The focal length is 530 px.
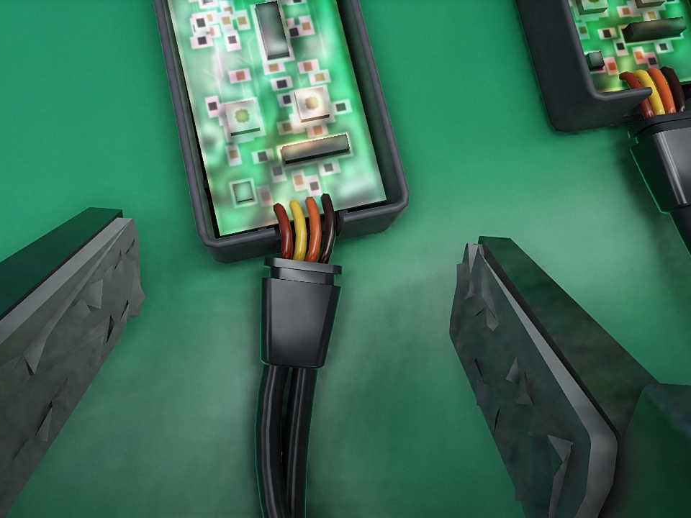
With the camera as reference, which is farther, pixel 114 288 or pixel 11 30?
pixel 11 30

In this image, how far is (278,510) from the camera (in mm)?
83

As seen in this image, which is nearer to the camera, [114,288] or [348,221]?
[114,288]

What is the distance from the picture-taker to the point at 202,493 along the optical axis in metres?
0.088

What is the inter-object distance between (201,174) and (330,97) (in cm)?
2.7

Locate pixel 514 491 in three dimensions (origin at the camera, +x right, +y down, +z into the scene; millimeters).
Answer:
(30, 41, 94)

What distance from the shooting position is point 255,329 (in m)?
0.094

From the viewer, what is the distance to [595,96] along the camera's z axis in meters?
0.094

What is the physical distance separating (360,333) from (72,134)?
0.215 ft

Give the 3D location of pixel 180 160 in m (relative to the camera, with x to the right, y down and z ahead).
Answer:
(-0.031, -0.019, 0.099)

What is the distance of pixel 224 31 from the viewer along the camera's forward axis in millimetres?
94

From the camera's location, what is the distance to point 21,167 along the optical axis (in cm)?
9.5

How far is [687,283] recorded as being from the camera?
0.105 meters

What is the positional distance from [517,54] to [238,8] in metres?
0.058

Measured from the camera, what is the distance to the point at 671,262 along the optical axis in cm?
10.6

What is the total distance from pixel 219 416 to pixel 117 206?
0.043 m
